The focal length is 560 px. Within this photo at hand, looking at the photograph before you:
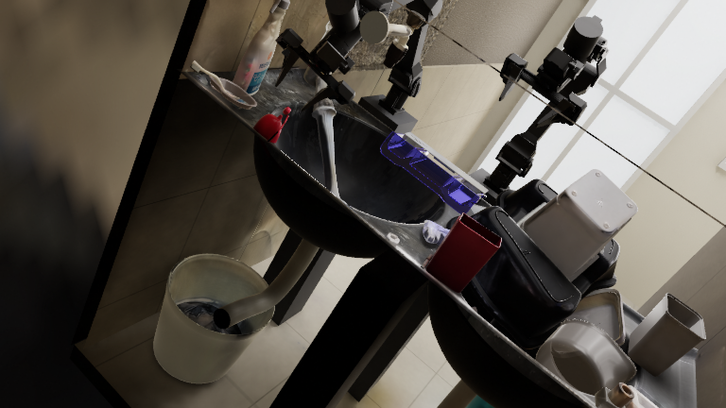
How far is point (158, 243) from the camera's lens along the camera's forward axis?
1494 millimetres

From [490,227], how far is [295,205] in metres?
0.39

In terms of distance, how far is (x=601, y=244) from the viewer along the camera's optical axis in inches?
41.46

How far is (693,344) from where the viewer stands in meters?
1.05

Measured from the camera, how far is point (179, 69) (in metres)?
1.14

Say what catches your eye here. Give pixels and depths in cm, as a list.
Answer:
- off-white bucket (216, 278): 174.5 cm
- dark red cutlery holder (462, 254): 96.9 cm
- white spray bottle (254, 73): 119.2 cm
- purple plastic container (399, 148): 133.9 cm
- grey rectangular container (654, 348): 108.0 cm
- red cup (270, 130): 109.2 cm

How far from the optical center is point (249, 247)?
2.01m

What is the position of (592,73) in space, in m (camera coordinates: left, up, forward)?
(-0.576, 0.329, 1.404)

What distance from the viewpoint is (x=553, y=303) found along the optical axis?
3.415 ft

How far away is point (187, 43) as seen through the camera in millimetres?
1132

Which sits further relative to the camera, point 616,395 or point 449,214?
point 449,214

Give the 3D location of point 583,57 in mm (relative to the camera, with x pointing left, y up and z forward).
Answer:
(-443, 295, 1122)

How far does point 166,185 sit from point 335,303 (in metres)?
1.03

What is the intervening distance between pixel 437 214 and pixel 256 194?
0.73 meters

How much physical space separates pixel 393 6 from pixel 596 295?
78.1 cm

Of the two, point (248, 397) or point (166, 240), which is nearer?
point (166, 240)

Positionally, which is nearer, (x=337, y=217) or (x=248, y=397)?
(x=337, y=217)

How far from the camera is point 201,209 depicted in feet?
5.12
